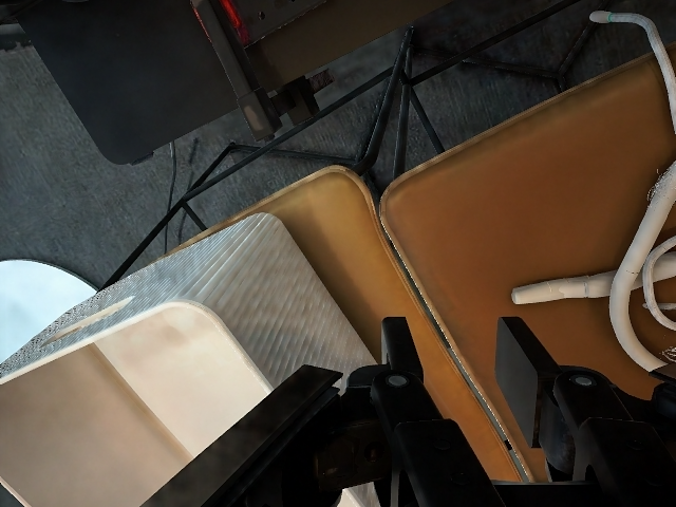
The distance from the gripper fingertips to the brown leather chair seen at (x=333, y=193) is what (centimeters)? 27.7 centimetres.
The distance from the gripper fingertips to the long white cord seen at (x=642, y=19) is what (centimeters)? 37.3 centimetres.
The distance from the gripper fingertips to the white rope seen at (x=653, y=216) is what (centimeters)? 30.1 centimetres.
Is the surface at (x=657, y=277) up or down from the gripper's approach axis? Down.
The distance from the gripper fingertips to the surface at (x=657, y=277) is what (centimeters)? 34.2 centimetres.
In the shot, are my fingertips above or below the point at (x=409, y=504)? Above.
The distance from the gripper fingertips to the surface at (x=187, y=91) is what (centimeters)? 33.3 centimetres.
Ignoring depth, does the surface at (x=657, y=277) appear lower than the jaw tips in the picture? No.
